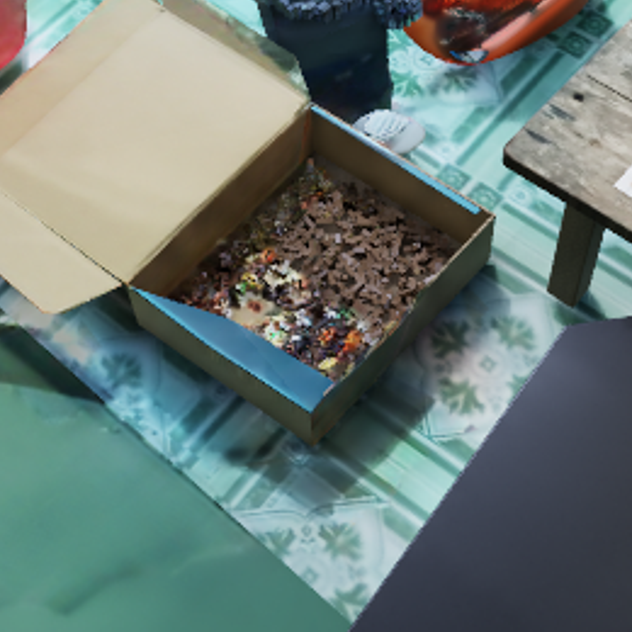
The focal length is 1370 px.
Please give distance of pixel (572, 181) from the cardboard box at pixel (205, 154). No need to be exact. Answer in a sentence. Answer: They're about 0.5 m apart.
Length of the straight line joining pixel (346, 100) and pixel (353, 222)? No need to be exact. Tell me briefly. Answer: Around 0.2 m.
Report the depth value at the cardboard box at pixel (205, 154). No need to be exact. Answer in a sentence. Answer: It's about 1.7 m away.
Distance of pixel (572, 181) from the lens? No need to be exact. Answer in a sentence. Answer: It's 1.4 m away.
What's the z-distance of pixel (353, 222) from the camera? No need to be exact. Answer in a sentence. Answer: The camera is 1.8 m from pixel (353, 222).
